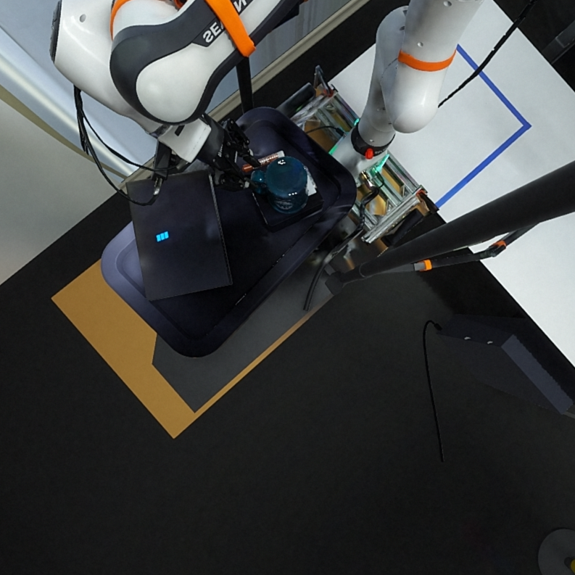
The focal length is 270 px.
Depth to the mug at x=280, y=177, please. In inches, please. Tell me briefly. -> From the viewpoint of this photo, the mug at x=280, y=177 is 23.7in away.
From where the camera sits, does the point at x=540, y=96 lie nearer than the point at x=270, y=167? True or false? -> False
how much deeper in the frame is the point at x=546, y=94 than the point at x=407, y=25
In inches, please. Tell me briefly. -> The point at x=546, y=94 sits deeper in the scene than the point at x=407, y=25, by 21.2in.
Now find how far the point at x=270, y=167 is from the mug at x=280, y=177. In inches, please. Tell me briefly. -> The 3D distance between the mug at x=280, y=177 and the point at x=270, y=167 comes to 1.2in.
